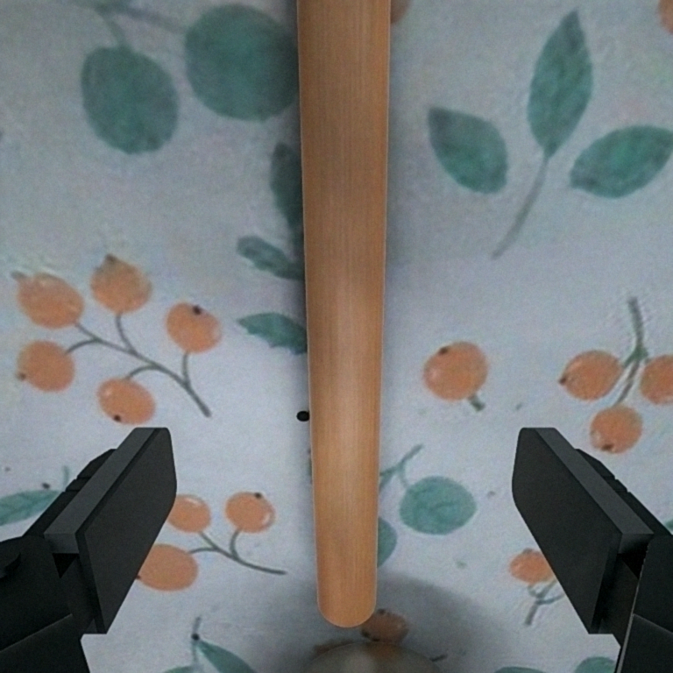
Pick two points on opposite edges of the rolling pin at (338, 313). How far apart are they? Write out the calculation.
True size ≈ 2.5 cm
Edges: (306, 313), (383, 313)
Size in pixels = 383 - 306 = 77 px
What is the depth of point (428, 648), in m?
0.218
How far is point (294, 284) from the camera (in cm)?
16.0
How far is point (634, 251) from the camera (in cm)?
15.7
